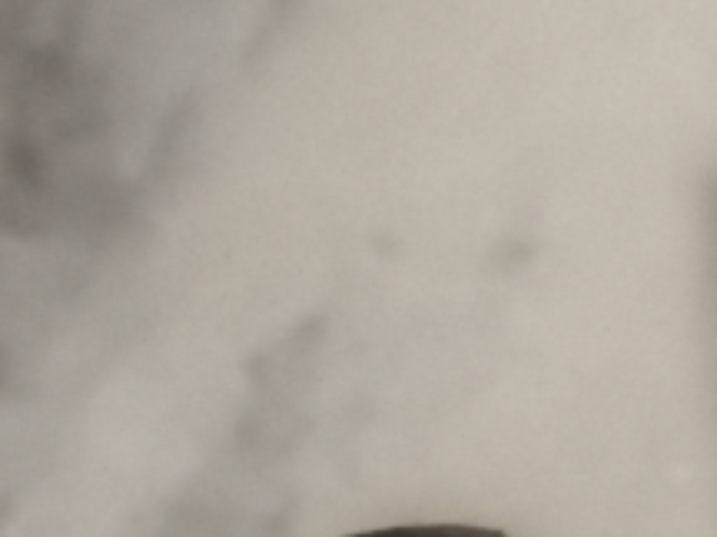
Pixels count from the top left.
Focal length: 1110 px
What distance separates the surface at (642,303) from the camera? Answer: Around 10.3 cm.
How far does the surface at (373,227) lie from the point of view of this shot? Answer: Around 10.3 cm.
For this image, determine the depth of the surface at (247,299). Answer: Around 10.5 cm.
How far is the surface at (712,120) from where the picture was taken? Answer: Around 9.8 cm.
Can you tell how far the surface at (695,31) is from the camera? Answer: Around 9.6 cm.
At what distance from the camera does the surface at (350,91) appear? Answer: Around 10.0 cm.
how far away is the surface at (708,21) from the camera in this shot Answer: Around 9.6 cm.
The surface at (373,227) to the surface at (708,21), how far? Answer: Around 3.6 cm.
